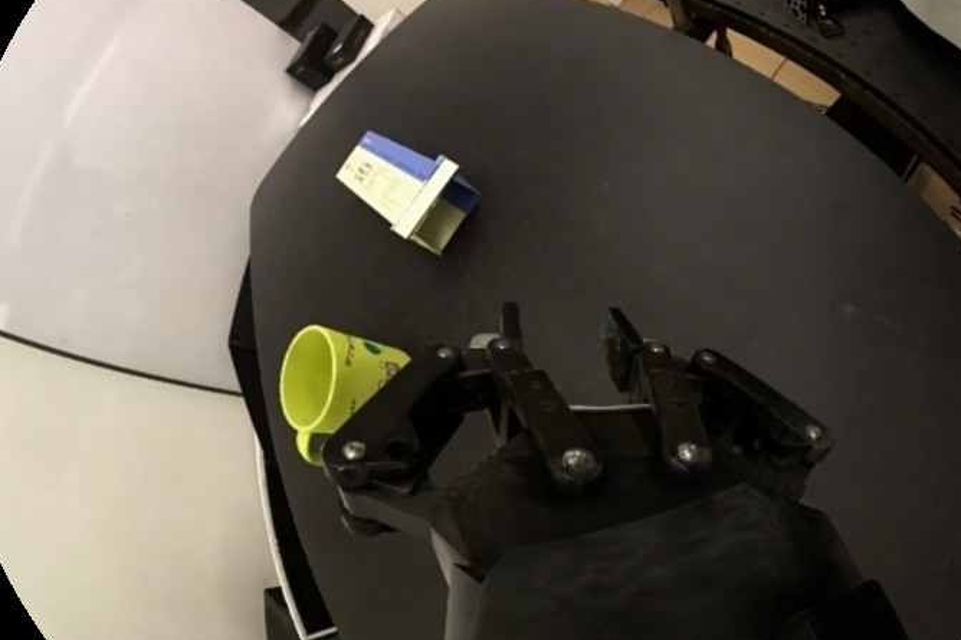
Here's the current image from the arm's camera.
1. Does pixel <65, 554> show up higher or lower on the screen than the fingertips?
lower
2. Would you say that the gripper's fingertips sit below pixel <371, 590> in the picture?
no
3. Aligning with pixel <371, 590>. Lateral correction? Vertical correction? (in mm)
158 mm to the left, 305 mm down
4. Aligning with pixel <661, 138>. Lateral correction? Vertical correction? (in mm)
108 mm to the right, 91 mm up
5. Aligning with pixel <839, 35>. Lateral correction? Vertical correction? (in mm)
280 mm to the right, 226 mm up
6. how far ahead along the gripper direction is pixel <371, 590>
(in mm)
~12 mm
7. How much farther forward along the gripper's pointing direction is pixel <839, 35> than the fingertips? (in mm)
~114 mm
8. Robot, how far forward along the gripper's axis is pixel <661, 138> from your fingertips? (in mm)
~156 mm
